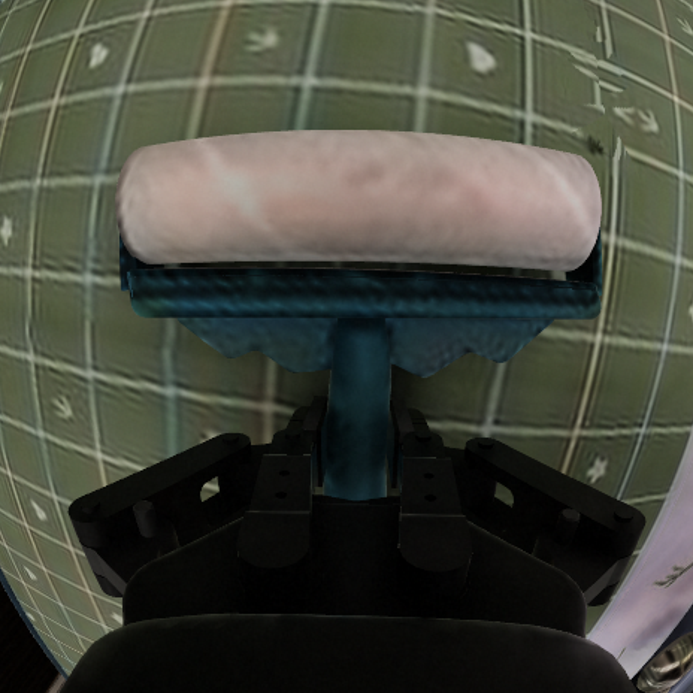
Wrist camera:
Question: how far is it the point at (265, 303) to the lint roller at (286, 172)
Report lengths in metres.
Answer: 0.04 m.

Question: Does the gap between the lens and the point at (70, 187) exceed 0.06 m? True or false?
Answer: True.

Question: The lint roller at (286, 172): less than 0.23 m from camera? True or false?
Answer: True.

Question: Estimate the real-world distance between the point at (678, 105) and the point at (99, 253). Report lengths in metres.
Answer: 0.32 m.

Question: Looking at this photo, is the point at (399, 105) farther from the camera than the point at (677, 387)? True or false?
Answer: False.

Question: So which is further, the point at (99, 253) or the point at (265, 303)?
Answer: The point at (99, 253).

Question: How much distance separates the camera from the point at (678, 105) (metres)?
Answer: 0.12 m.

